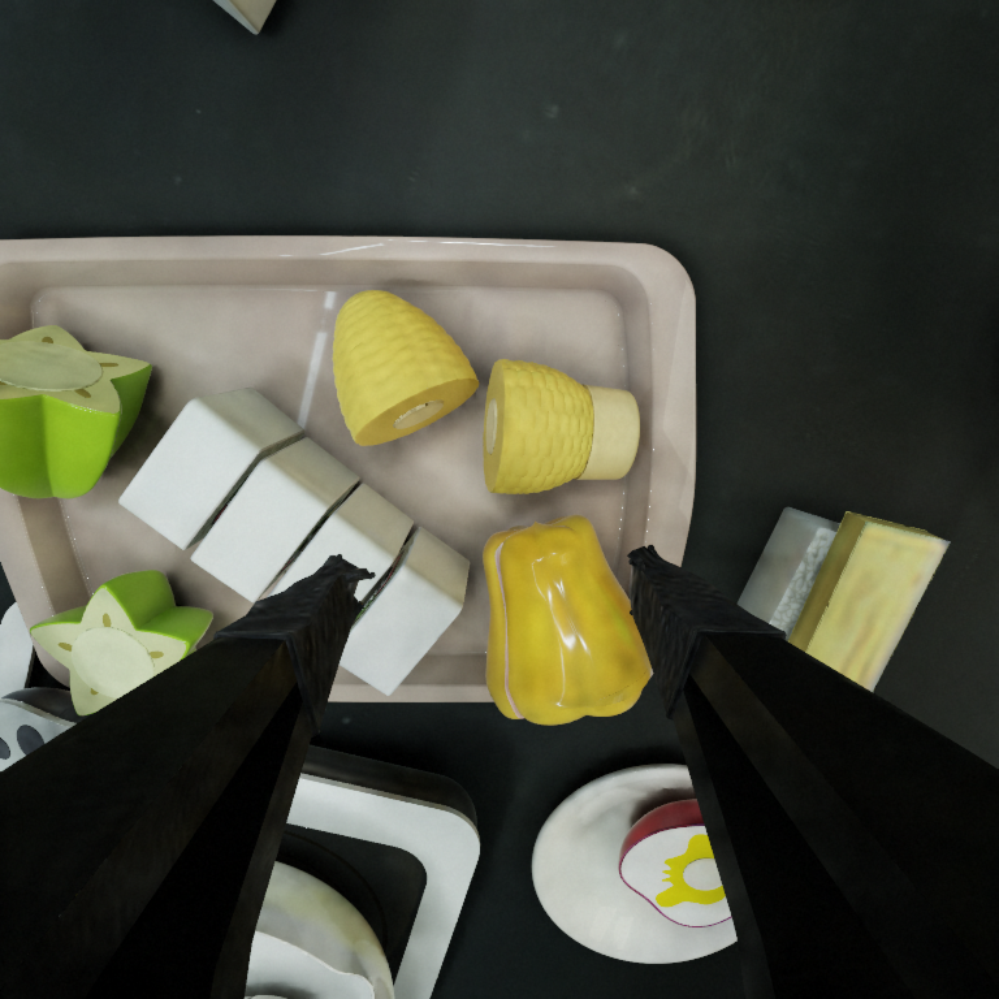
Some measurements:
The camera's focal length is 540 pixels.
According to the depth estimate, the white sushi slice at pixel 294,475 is 146 millimeters from the camera.
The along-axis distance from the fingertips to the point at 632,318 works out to 81 millimeters.
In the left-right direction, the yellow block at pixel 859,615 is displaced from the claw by 106 millimeters to the right.
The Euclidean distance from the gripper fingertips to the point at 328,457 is 85 millimeters.
